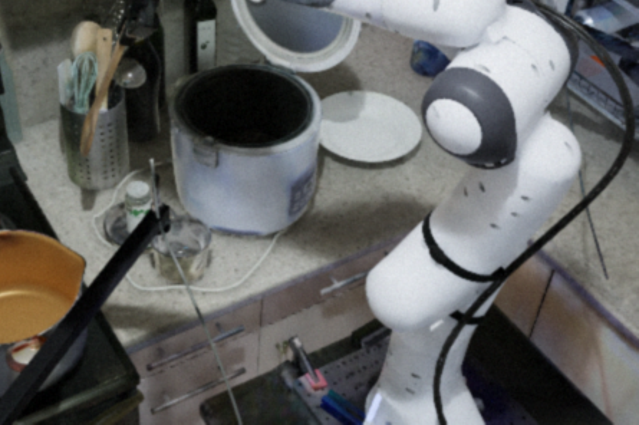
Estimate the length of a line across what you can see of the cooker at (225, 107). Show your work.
True span ≈ 27.3 cm
Edge pixels: (173, 92), (319, 134)
Apparent span = sqrt((319 - 173)^2 + (134 - 92)^2) = 152 px
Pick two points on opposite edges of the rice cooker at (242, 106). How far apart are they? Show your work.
True span ≈ 23.8 cm
Edge pixels: (178, 106), (313, 106)
Apparent span = 313 - 178 = 135 px
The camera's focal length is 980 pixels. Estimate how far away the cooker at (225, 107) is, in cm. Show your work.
Distance from the camera = focal length * true span / apparent span = 980 * 27.3 / 152 = 176.0 cm
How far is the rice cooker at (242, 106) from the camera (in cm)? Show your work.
Distance from the camera = focal length * true span / apparent span = 980 * 23.8 / 135 = 172.8 cm
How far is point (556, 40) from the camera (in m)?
1.074
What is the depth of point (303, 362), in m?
1.621
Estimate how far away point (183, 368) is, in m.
1.786
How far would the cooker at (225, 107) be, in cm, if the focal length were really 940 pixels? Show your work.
Distance from the camera = focal length * true span / apparent span = 940 * 27.3 / 152 = 168.8 cm
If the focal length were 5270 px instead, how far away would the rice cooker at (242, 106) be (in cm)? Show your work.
Distance from the camera = focal length * true span / apparent span = 5270 * 23.8 / 135 = 929.1 cm
